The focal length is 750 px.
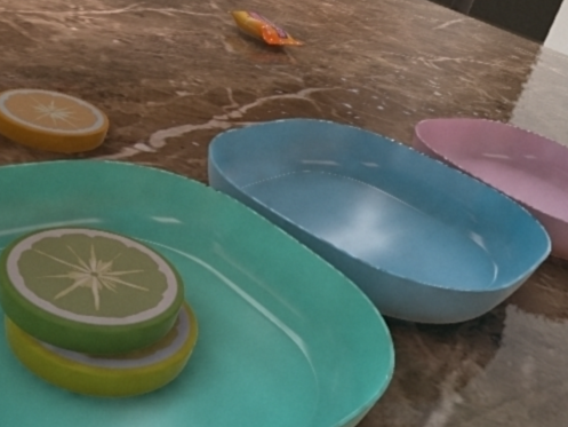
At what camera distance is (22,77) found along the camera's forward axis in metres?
0.37

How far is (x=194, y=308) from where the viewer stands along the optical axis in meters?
0.23

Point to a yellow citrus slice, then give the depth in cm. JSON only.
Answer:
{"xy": [157, 368], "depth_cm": 18.7}

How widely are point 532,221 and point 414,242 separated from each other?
53mm

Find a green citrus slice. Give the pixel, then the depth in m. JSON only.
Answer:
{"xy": [126, 299], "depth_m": 0.194}

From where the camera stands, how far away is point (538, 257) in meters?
0.31

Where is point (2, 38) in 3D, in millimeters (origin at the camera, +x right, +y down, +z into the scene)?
(-158, -98, 413)

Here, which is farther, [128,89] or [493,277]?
[128,89]

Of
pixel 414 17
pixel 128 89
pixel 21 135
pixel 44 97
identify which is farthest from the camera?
pixel 414 17

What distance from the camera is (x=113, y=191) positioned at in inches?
10.18

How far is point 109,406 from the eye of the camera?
0.18m

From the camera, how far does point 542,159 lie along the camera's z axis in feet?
1.54

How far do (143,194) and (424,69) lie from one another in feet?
1.51

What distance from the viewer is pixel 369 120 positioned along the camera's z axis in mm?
479

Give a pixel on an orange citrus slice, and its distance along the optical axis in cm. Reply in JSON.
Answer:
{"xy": [40, 120], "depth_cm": 30.8}

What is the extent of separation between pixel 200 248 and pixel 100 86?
0.549ft

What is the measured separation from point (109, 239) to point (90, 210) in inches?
1.65

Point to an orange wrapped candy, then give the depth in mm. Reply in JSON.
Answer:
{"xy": [245, 21], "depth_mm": 583}

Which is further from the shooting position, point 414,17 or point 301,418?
point 414,17

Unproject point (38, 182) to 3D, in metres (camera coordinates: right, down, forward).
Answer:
(-0.080, -0.010, 0.240)

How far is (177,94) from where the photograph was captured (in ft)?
1.36
